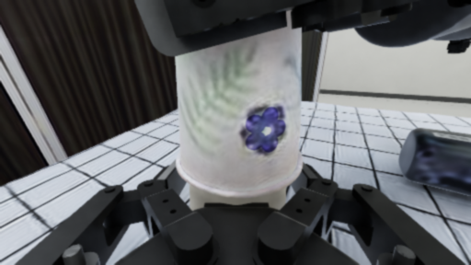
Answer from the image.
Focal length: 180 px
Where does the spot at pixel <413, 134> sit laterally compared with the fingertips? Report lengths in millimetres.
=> right: 164
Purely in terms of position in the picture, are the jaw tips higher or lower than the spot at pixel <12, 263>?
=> Higher.
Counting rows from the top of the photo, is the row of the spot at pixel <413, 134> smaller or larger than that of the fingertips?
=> Smaller.
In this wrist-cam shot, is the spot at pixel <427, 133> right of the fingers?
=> Yes.
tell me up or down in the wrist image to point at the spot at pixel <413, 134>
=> up
